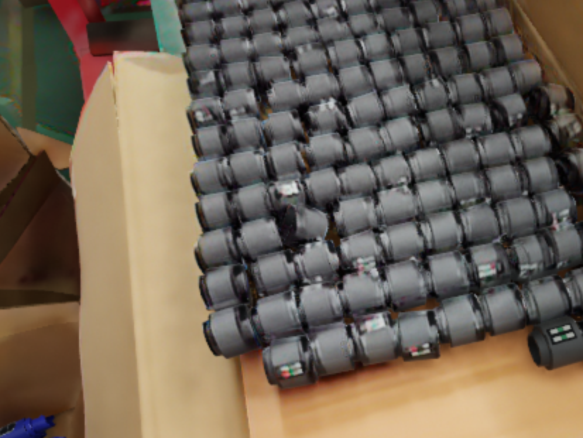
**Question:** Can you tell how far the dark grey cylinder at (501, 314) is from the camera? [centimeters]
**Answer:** 24.3 centimeters

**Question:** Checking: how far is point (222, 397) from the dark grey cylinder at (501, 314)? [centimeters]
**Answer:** 18.3 centimeters

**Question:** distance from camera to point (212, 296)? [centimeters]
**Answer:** 29.8 centimeters

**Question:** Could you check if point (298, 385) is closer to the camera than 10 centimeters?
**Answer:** no

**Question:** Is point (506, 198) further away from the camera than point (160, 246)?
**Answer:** no

